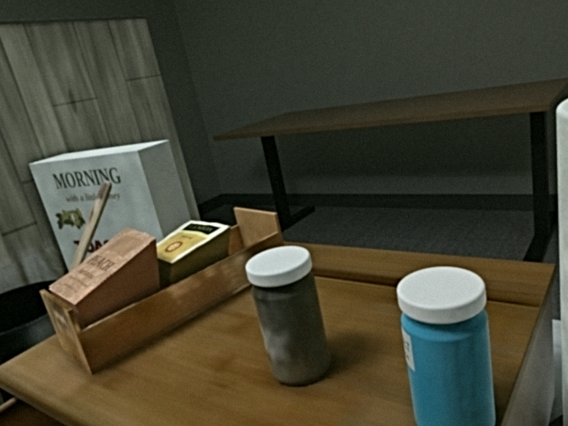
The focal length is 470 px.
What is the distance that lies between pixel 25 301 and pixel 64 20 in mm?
392

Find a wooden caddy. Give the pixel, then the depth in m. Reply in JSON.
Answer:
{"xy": [199, 294], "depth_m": 0.433}

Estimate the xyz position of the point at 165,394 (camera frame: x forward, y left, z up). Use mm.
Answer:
(330, 82, -127)

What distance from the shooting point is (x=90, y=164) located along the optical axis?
1.915 feet

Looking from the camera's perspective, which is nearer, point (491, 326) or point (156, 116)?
point (491, 326)

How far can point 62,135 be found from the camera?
2.235 feet

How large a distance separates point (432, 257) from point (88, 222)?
1.211 ft

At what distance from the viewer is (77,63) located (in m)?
0.70

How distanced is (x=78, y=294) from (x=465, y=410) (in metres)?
0.29

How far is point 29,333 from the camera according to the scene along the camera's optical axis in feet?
1.61

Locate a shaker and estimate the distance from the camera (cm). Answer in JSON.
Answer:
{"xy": [289, 344], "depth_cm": 29.6}

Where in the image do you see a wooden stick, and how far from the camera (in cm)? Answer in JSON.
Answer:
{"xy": [103, 194], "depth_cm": 50.7}

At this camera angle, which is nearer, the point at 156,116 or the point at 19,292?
the point at 19,292

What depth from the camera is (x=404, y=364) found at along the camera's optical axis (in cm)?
30.5

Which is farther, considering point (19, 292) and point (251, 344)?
point (19, 292)

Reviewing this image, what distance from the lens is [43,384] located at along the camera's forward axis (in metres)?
0.38

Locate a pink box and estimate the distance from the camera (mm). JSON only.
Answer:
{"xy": [126, 265], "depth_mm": 382}

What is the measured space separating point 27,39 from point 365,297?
568mm

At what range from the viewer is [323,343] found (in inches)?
12.16

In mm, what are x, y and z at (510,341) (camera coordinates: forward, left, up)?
(303, -151, -86)

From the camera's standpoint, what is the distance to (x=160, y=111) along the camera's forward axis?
81.2cm
